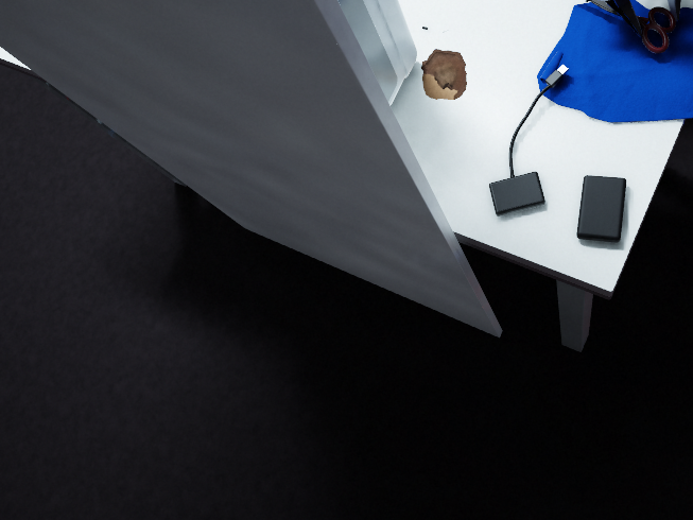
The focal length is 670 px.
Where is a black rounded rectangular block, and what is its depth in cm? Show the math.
Location: (604, 201)
Edge pixels: (598, 240), (604, 176)
Apparent size = sqrt((604 - 598)^2 + (240 - 176)^2) = 64 px
True size: about 9.4 cm
Distance = focal length * true size / apparent size = 670 * 9.4 / 64 = 98.4 cm
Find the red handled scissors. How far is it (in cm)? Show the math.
Location: (673, 22)
Edge pixels: (642, 33), (675, 26)
Apparent size = sqrt((675 - 642)^2 + (33 - 26)^2) = 34 px
True size: about 4.8 cm
Distance = focal length * true size / apparent size = 670 * 4.8 / 34 = 94.6 cm
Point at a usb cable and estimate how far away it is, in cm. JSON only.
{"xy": [552, 80], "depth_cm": 99.2}
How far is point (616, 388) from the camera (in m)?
1.580
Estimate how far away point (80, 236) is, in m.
2.072
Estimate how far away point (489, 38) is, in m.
1.071
